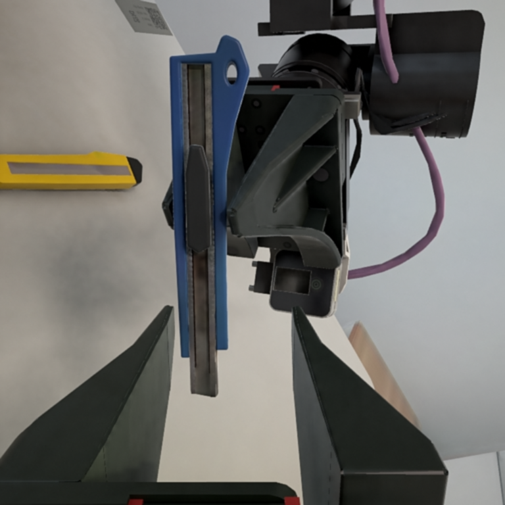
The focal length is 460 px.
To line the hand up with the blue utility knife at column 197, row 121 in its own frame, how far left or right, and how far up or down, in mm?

You'd move 12 millimeters left and 75 millimeters up.

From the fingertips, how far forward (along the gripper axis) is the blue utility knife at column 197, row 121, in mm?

Roughly 15 millimeters.

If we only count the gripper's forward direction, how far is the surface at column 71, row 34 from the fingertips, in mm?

368 millimeters.

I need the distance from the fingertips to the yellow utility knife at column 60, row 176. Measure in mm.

I'd put it at 263 millimeters.

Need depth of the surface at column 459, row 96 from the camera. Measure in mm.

The surface at column 459, row 96 sits about 260 millimeters away.

